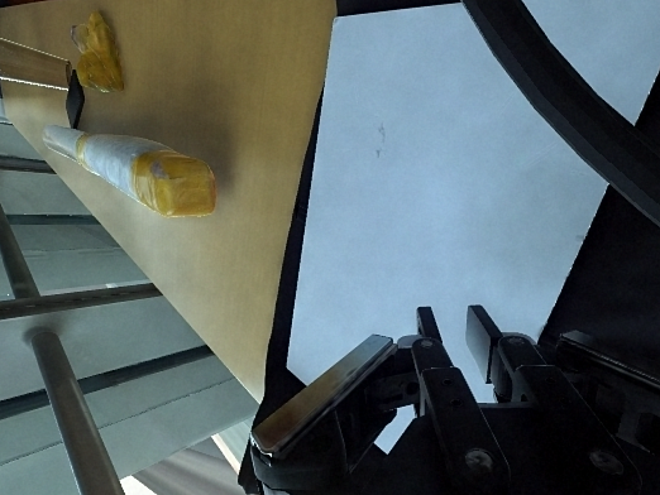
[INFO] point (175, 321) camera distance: 30.1 inches.
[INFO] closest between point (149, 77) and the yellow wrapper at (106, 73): Point (149, 77).
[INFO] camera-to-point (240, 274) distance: 16.9 inches.
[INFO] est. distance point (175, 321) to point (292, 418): 30.2 inches.
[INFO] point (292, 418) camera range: 3.2 inches.
